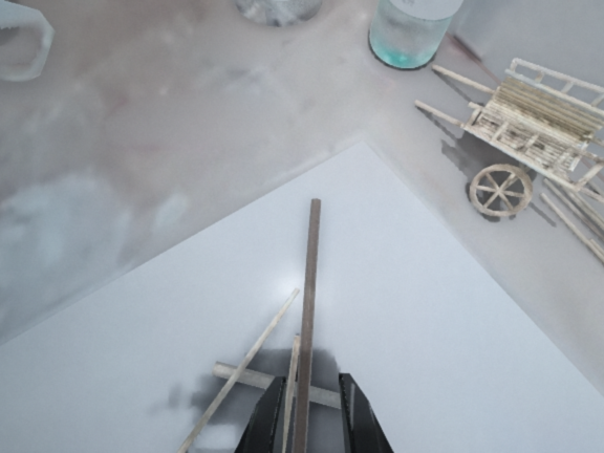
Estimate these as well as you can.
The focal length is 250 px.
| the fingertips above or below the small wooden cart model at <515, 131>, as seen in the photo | Below |
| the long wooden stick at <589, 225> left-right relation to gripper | Right |
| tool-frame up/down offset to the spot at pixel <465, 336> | 21 millimeters down |
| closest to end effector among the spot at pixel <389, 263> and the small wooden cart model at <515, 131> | The spot at pixel <389, 263> |
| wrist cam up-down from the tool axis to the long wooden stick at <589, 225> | 33 millimeters up |
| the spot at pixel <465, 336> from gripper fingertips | 109 millimeters |
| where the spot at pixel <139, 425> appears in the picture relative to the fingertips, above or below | Below |
